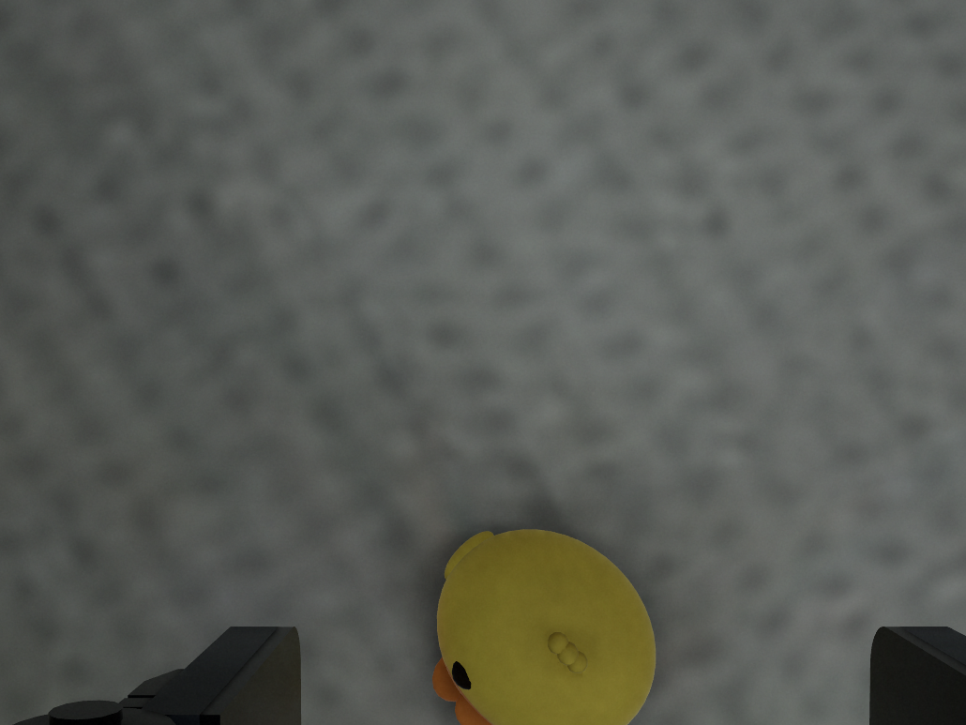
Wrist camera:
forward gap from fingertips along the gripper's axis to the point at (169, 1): 3 inches
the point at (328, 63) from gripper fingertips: 5 inches
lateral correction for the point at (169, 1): Left
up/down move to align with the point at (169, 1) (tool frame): 4 inches up
